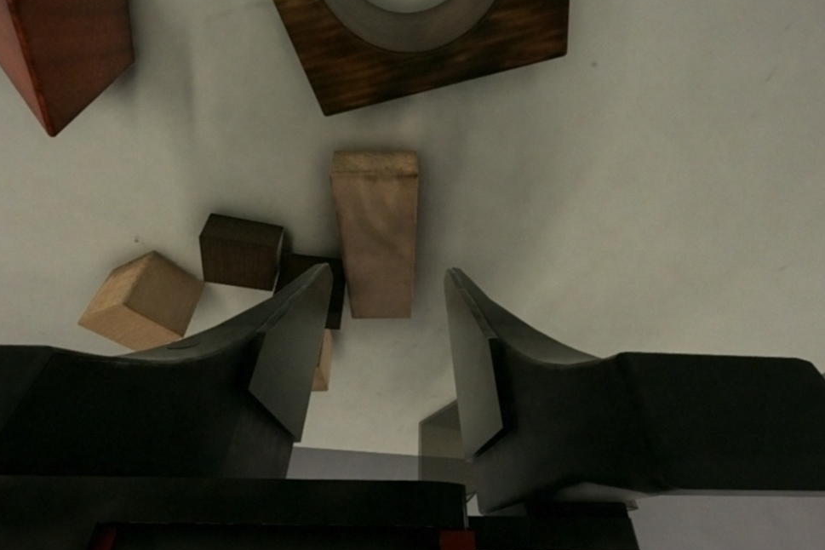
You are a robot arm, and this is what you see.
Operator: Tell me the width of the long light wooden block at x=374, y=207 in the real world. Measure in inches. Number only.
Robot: 1.2
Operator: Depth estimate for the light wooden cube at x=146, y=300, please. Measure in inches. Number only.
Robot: 6.5
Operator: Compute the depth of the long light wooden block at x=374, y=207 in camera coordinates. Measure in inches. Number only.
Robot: 5.5
